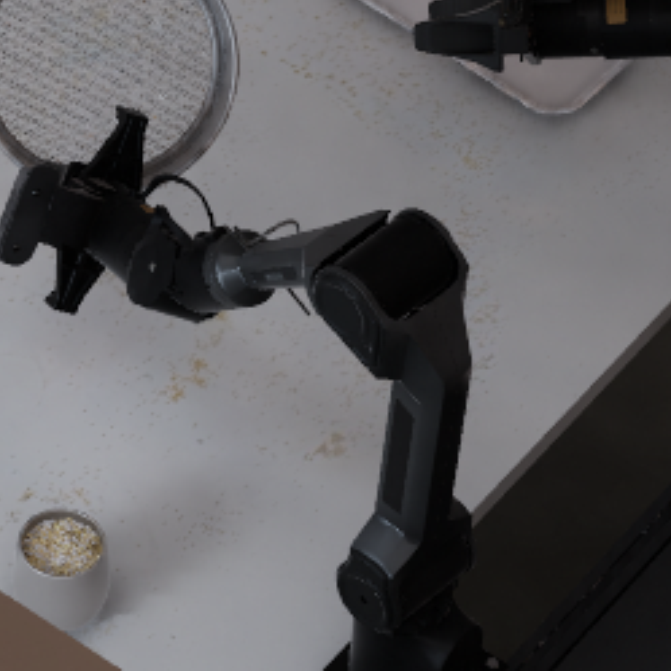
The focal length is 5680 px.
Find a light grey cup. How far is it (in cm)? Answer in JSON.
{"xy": [82, 602], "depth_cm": 430.9}
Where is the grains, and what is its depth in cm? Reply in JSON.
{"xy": [68, 556], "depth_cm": 431.1}
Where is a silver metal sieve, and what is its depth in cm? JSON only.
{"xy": [227, 47], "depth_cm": 443.6}
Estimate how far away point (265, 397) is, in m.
4.505
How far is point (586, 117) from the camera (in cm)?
470.5
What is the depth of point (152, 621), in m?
4.358
